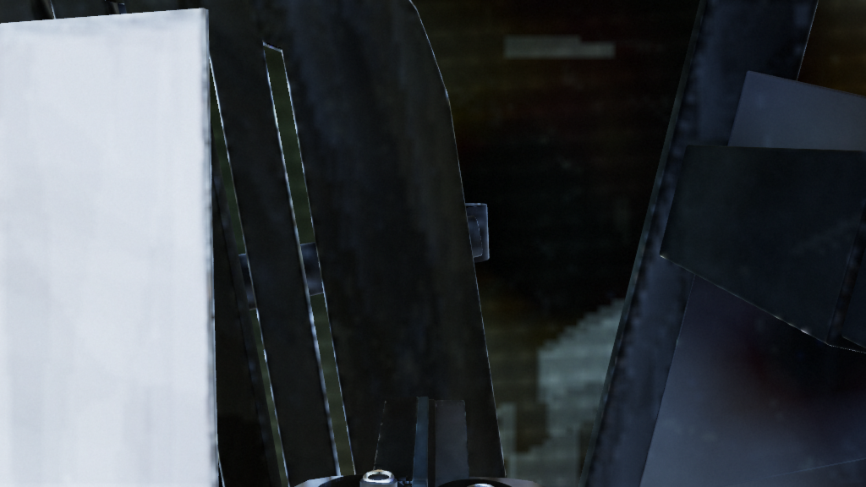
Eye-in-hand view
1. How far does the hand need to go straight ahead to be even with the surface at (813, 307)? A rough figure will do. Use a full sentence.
The gripper's remaining advance to be level with the surface at (813, 307) is 0.25 meters.
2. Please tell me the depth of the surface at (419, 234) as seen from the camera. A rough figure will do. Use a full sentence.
The surface at (419, 234) lies at roughly 0.31 meters from the camera.
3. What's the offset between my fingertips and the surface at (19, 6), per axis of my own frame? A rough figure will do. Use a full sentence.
The displacement from the fingertips to the surface at (19, 6) in the end-effector frame is 0.14 meters left, 0.10 meters up and 0.17 meters forward.
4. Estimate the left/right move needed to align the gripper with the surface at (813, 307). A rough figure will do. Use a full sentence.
To line the gripper up with the surface at (813, 307), it needs to move 0.18 meters right.
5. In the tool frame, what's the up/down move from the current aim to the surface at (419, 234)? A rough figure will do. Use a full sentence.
Measured in the wrist cam image, the surface at (419, 234)'s vertical distance from the end effector's aim line is 0.02 meters up.
